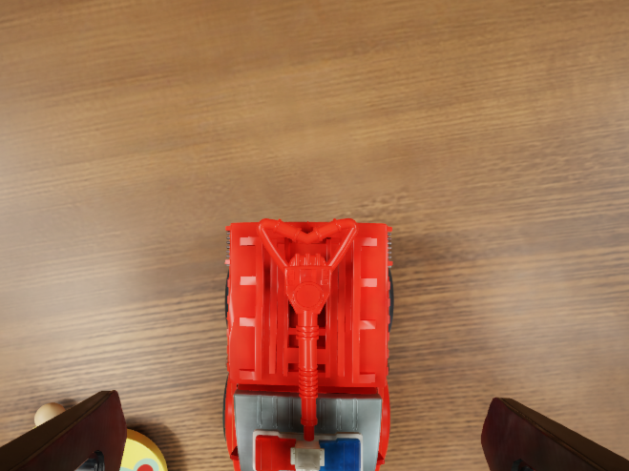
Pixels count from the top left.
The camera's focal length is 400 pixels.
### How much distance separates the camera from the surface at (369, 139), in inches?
7.1

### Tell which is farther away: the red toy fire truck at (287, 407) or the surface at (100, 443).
red toy fire truck at (287, 407)

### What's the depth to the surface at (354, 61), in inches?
7.2

